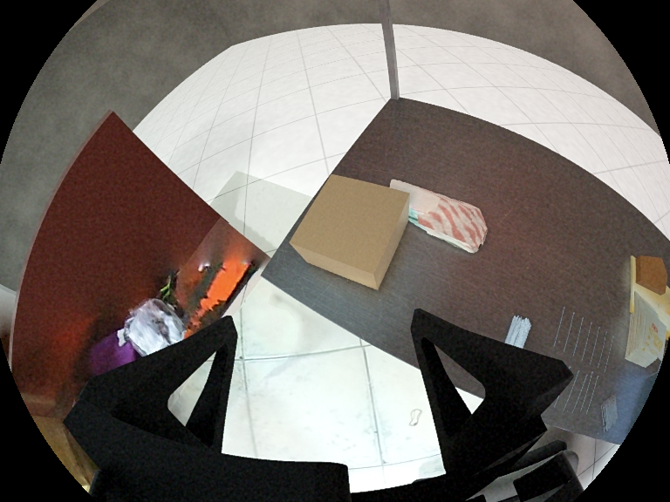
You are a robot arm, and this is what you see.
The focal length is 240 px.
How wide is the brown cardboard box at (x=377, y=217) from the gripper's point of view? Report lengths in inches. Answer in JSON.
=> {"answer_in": 8.9}
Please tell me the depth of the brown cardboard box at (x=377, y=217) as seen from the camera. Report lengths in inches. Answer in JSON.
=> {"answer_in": 19.7}
